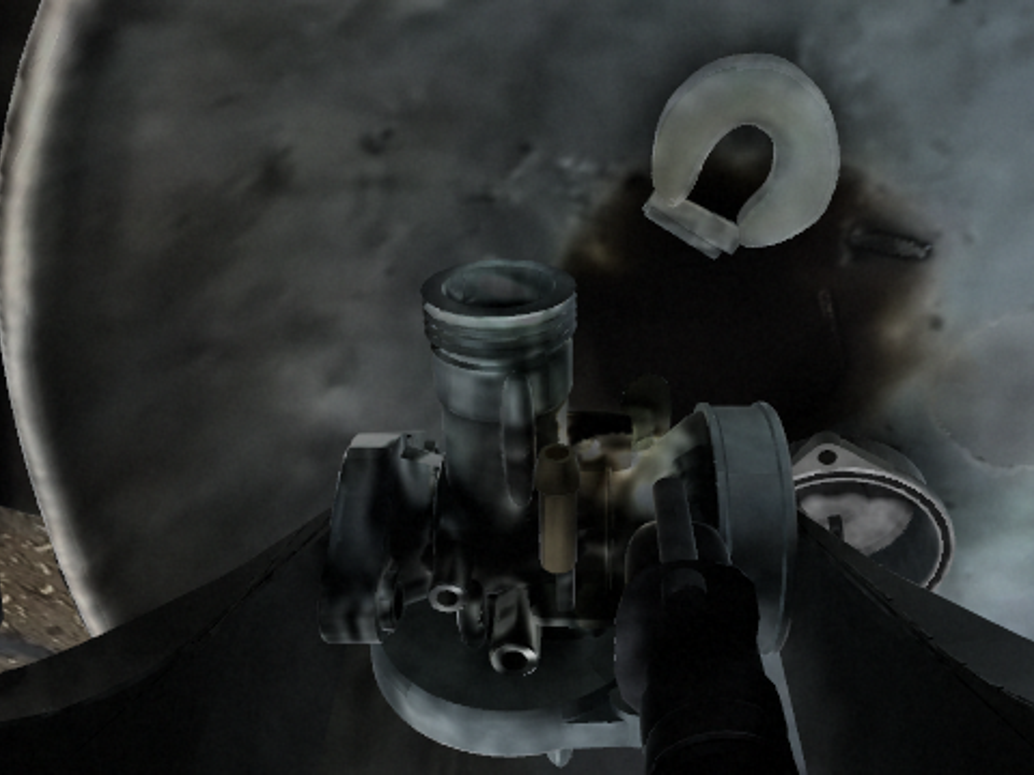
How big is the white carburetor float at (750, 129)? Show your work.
Actual size: about 4.3 cm
Edges: (729, 253), (763, 54)
Apparent size = sqrt((763 - 729)^2 + (253 - 54)^2) = 202 px
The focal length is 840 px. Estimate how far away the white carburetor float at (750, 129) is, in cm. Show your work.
Distance = focal length * actual size / apparent size = 840 * 4.3 / 202 = 17.9 cm
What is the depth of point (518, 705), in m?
0.137
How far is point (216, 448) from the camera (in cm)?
16.3
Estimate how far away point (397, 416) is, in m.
0.204
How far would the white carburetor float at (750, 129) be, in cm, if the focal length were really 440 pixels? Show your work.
Distance = focal length * actual size / apparent size = 440 * 4.3 / 202 = 9.4 cm
